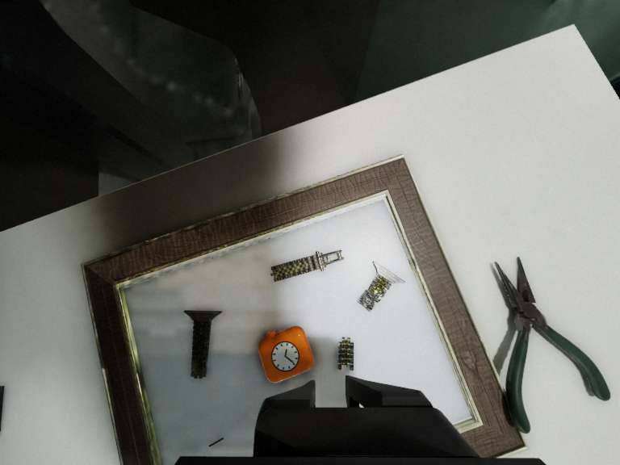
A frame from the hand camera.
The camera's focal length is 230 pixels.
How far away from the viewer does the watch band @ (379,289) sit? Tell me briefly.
7.7 inches from the camera.
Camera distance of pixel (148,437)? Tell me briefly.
That's 7.2 inches.
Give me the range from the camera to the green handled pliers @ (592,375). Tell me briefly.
I'd say 7.3 inches.
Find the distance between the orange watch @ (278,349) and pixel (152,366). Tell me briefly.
They're about 4.4 inches apart.
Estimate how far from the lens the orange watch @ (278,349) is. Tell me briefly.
7.2 inches, roughly.
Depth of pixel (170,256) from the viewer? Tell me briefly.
8.0 inches, roughly.
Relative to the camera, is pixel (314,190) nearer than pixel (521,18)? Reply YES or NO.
YES
